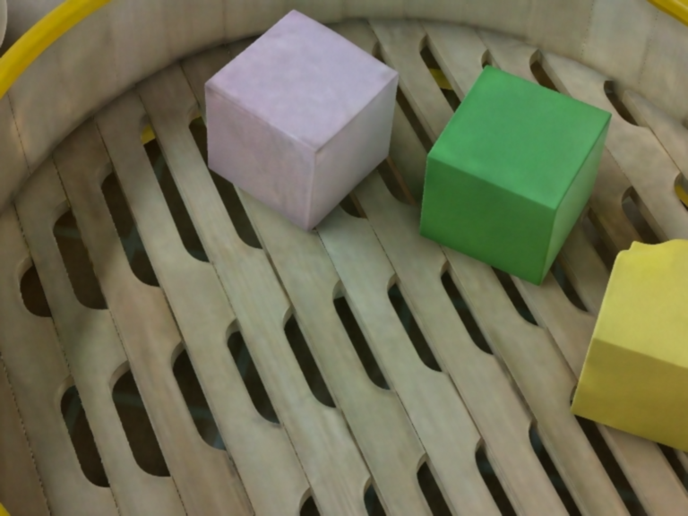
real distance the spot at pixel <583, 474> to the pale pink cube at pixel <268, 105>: 11 cm
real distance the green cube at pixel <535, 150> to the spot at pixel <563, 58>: 7 cm
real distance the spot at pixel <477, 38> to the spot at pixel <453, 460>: 13 cm
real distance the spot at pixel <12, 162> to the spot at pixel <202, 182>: 5 cm
